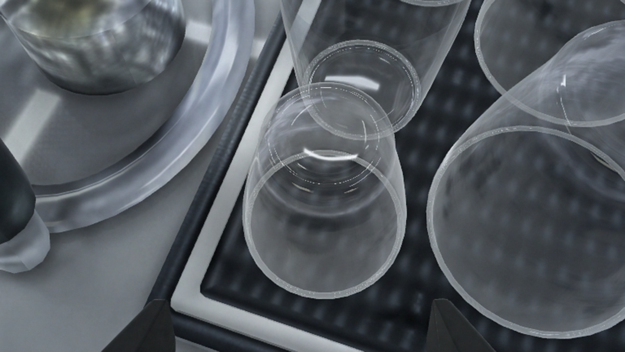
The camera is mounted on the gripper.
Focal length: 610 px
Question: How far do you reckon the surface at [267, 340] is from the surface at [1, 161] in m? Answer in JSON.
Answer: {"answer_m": 0.090}

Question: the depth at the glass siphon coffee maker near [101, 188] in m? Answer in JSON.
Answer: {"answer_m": 0.207}

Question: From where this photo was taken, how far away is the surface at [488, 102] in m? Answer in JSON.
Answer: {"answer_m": 0.221}

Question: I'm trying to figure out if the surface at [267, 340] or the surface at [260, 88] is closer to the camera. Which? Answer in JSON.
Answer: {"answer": "surface at [267, 340]"}

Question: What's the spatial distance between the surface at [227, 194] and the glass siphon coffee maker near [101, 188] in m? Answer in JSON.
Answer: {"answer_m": 0.044}

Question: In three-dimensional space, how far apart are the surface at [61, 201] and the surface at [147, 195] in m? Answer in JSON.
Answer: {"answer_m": 0.028}

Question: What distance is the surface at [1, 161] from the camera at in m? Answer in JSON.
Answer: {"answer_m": 0.159}

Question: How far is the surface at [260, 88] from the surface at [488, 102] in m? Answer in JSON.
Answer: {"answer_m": 0.084}

